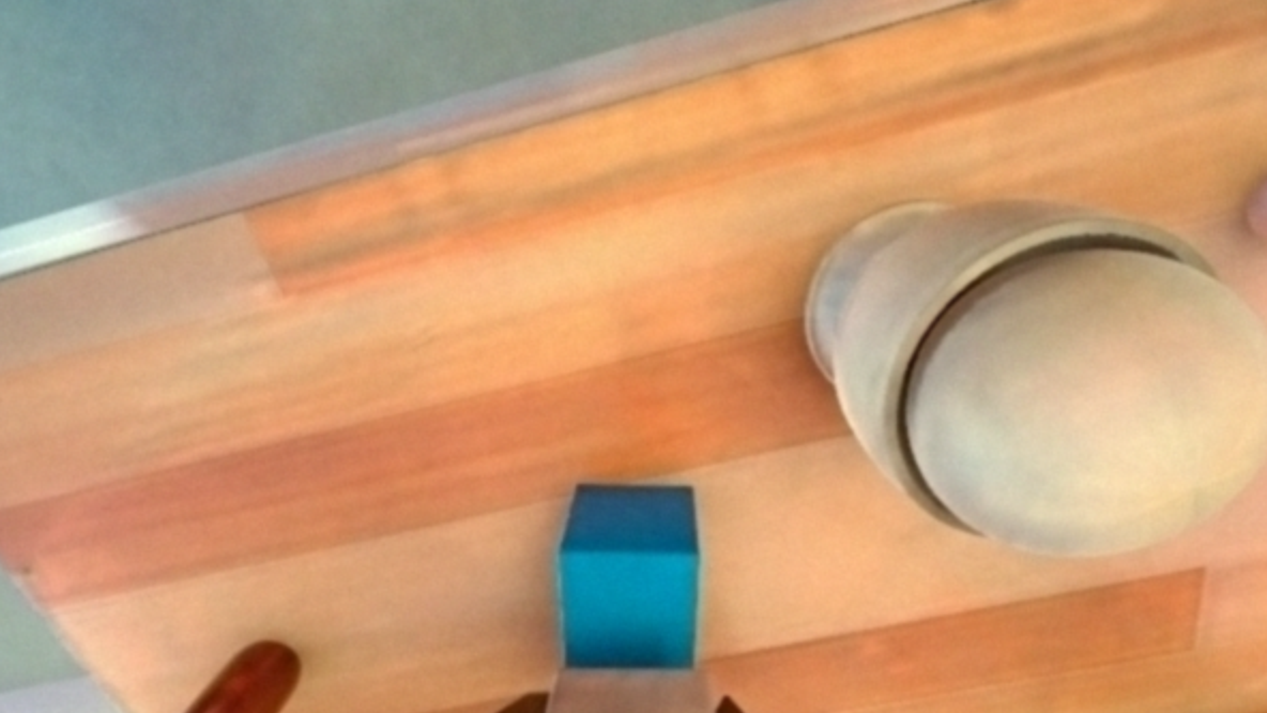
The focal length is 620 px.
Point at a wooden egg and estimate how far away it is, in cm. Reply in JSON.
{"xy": [1150, 425], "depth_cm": 6.3}
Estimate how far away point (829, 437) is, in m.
0.15
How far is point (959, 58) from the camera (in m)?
0.12
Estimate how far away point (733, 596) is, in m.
0.17
